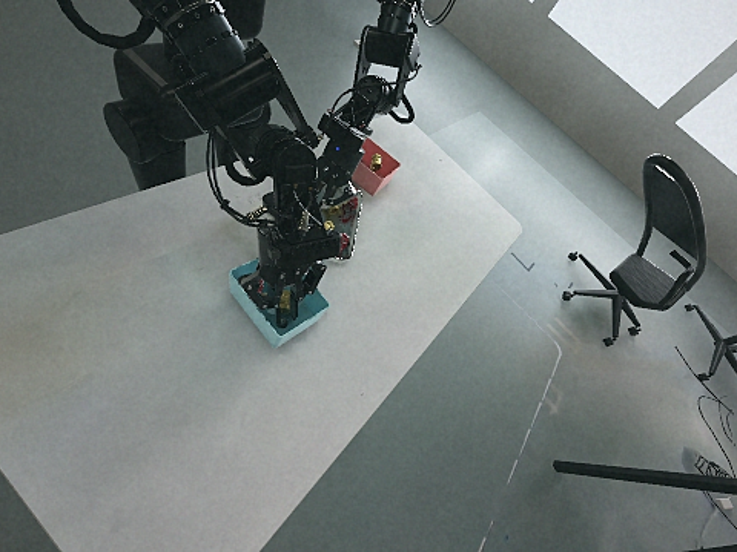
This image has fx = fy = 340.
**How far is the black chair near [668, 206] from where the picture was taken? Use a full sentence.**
The range from the camera to the black chair near [668, 206] is 1.35 m.

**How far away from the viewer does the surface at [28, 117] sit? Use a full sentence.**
In this image, the depth of the surface at [28, 117] is roughly 1.51 m.

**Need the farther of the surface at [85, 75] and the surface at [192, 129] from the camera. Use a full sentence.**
Between the surface at [85, 75] and the surface at [192, 129], the greater distance from the camera belongs to the surface at [85, 75].

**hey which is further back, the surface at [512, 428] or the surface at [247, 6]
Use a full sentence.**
Checking the surface at [512, 428] against the surface at [247, 6], the farther from the camera turns out to be the surface at [512, 428].

